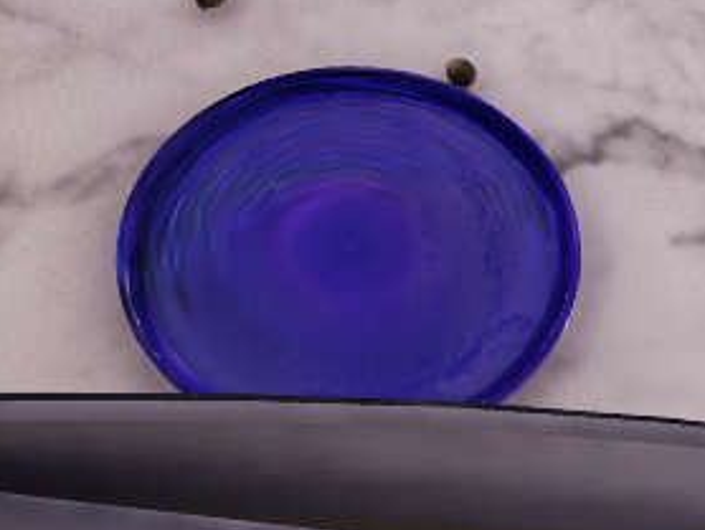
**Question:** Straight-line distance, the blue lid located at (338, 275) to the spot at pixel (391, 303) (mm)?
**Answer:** Roughly 12 mm in a straight line.

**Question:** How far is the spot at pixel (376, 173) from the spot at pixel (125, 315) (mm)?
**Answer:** Straight line: 57 mm.

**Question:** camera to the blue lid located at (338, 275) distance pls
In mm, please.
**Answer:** Somewhere near 272 mm.

